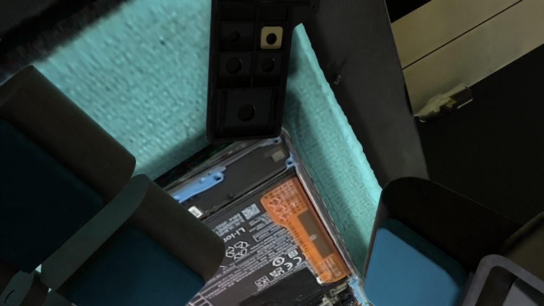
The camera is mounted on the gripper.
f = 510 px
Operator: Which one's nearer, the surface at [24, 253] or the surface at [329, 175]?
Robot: The surface at [24, 253].
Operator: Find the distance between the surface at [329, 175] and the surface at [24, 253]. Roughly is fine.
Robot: 5in.
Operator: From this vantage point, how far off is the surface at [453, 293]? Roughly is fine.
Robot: 3in.
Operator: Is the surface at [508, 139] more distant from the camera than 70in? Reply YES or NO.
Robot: NO.
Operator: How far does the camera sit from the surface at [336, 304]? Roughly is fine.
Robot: 10in.
